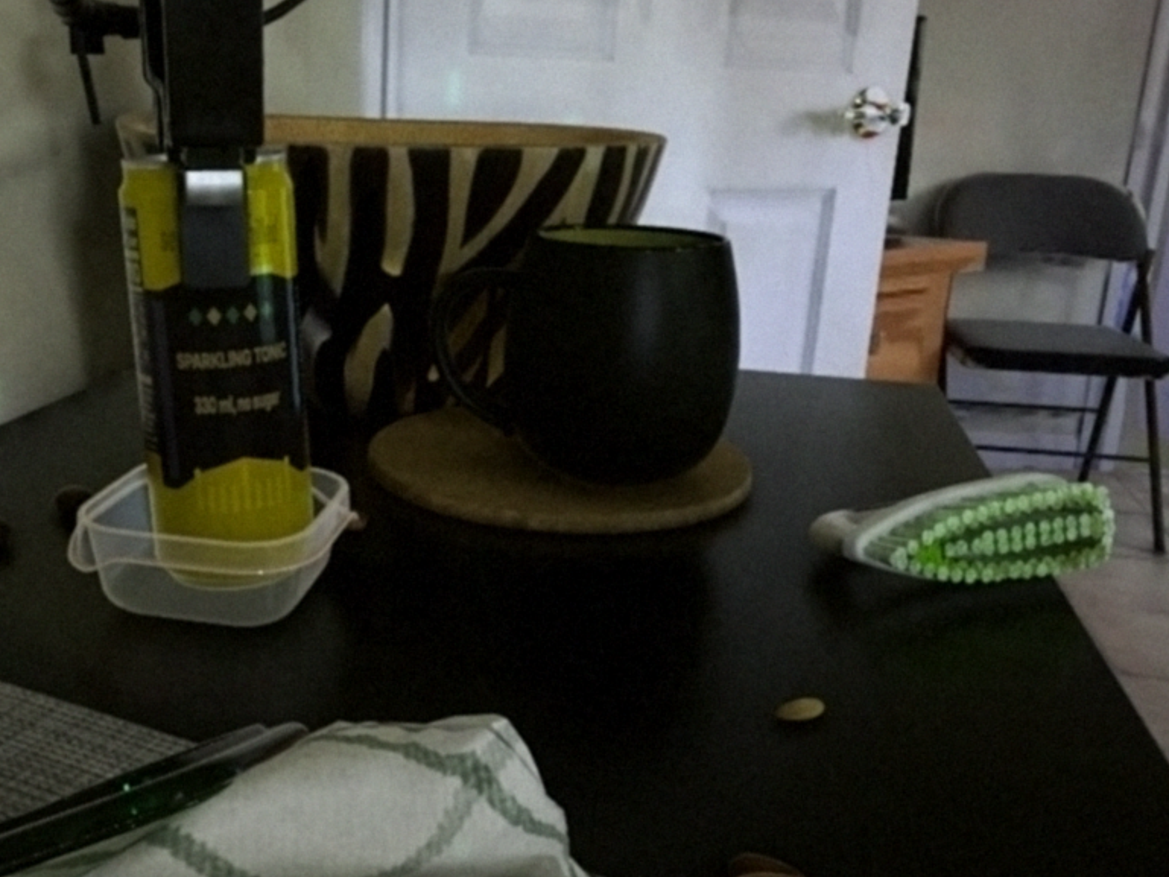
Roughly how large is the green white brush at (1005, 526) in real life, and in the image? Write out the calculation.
Physical size ~ 11.1 cm
Opposite edges: (815, 546), (1112, 516)
Size in the image = sqrt((1112 - 815)**2 + (546 - 516)**2) = 299 px
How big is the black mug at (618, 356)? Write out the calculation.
Physical size ~ 13.5 cm
Opposite edges: (432, 356), (739, 356)
Size in the image = 739 - 432 = 307 px
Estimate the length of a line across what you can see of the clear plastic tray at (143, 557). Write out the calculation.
Physical size ~ 8.9 cm
Opposite edges: (70, 541), (331, 548)
Size in the image = sqrt((331 - 70)**2 + (548 - 541)**2) = 261 px
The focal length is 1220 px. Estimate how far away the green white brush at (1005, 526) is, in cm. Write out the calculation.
Depth = focal length * physical size / size in the image = 1220 * 11.1 / 299 = 45.3 cm
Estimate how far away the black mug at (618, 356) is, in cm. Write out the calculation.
Depth = focal length * physical size / size in the image = 1220 * 13.5 / 307 = 53.6 cm
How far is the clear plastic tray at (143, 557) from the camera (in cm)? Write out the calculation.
Depth = focal length * physical size / size in the image = 1220 * 8.9 / 261 = 41.6 cm
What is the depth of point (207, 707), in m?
0.362
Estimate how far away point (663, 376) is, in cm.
49.6
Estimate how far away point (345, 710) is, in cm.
36.3
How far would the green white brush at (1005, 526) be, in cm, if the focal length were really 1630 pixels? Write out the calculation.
Depth = focal length * physical size / size in the image = 1630 * 11.1 / 299 = 60.5 cm
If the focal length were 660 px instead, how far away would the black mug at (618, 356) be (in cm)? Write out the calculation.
Depth = focal length * physical size / size in the image = 660 * 13.5 / 307 = 29.0 cm
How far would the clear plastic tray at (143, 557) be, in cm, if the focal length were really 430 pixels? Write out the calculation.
Depth = focal length * physical size / size in the image = 430 * 8.9 / 261 = 14.7 cm
